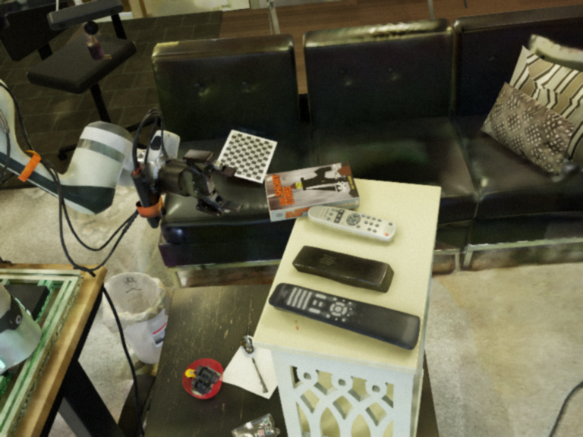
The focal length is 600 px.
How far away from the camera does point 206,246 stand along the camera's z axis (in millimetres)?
2377

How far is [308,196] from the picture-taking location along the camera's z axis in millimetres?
1151

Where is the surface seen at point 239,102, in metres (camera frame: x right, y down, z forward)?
(-0.221, -0.495, 2.561)

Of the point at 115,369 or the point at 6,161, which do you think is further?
the point at 115,369

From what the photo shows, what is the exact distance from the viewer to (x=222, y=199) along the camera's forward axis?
1237mm

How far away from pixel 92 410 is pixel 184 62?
4.691 ft

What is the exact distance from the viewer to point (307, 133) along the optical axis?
8.588 feet

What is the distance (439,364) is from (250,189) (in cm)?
97.7

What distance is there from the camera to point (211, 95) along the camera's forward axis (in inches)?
100.37

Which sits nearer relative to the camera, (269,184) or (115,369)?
(269,184)

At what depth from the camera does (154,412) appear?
170.8 cm

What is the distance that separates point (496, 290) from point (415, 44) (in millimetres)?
1037

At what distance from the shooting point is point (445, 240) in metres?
2.361

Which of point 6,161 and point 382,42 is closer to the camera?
point 6,161

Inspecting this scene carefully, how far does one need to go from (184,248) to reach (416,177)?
0.947 meters

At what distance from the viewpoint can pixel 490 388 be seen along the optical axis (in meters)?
2.097

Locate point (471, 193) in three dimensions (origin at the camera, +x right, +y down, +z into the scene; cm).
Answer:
(66.5, -9.4, 222.5)
